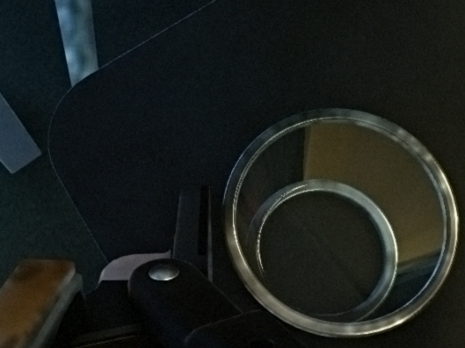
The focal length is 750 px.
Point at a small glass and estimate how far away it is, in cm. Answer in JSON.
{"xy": [363, 189], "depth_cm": 18.8}
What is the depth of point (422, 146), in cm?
16.1
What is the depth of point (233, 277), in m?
0.195
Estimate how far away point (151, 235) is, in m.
0.201
